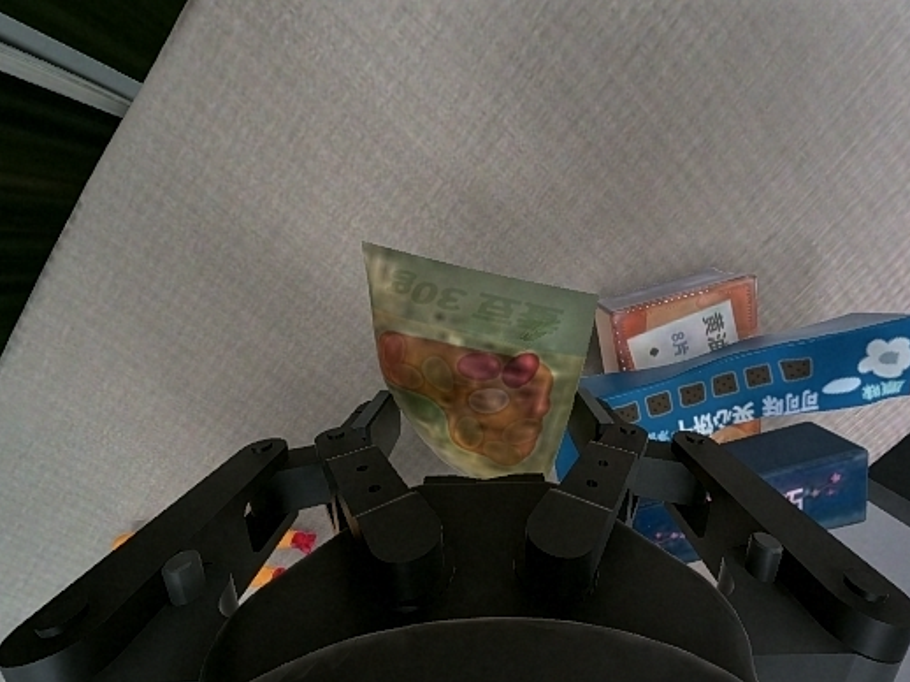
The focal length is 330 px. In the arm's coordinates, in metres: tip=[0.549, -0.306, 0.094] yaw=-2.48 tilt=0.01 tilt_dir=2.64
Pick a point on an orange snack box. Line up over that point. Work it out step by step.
Orange snack box: at (628, 333)
Where the gripper would land: (483, 346)
Gap right in the picture ≈ 0.092 m
Gap up in the picture ≈ 0.020 m
Picture right, in the arm's axes = (cos(yaw), sin(yaw)) = (cos(-2.48), sin(-2.48)) = (-0.789, -0.614)
Picture up, in the arm's axes = (-sin(yaw), cos(yaw)) = (0.614, -0.789)
Move = gap right × picture right + gap up × picture up = 0.092 × (-0.789, -0.614) + 0.020 × (0.614, -0.789) = (-0.060, -0.072) m
Target = tip + move = (0.549, -0.306) + (-0.060, -0.072) = (0.489, -0.378) m
Length of the move = √((-0.060)² + (-0.072)²) = 0.094 m
Already lined up (within 0.02 m)? 0.094 ≥ 0.02, so no
